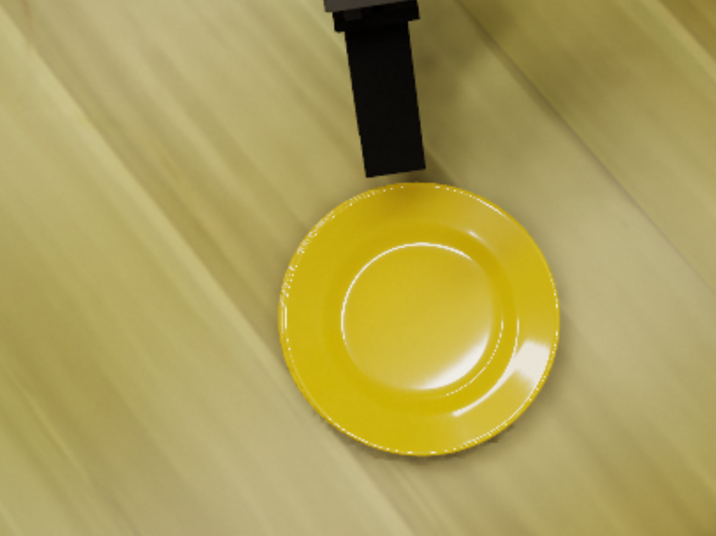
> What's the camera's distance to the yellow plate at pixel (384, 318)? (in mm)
748 mm or so.
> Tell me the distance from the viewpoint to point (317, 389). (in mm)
735 mm, roughly.
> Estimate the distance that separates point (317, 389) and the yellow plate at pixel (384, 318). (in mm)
roughly 53 mm
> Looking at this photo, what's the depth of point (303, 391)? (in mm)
The depth is 734 mm.
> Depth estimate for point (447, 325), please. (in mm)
About 746 mm from the camera.
